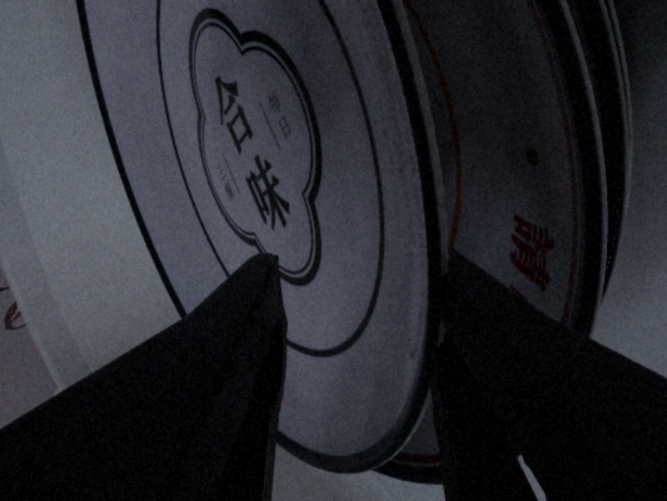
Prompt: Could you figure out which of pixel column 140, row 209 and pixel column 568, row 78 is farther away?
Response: Pixel column 140, row 209

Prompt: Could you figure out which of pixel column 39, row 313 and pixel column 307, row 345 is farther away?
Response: Pixel column 39, row 313

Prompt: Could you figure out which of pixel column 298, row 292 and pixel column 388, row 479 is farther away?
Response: Pixel column 388, row 479

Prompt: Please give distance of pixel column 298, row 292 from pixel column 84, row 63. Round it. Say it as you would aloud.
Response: Seventeen centimetres

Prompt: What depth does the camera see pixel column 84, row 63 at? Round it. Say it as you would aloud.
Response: Twenty-seven centimetres

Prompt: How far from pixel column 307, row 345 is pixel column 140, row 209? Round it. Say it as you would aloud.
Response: Ten centimetres

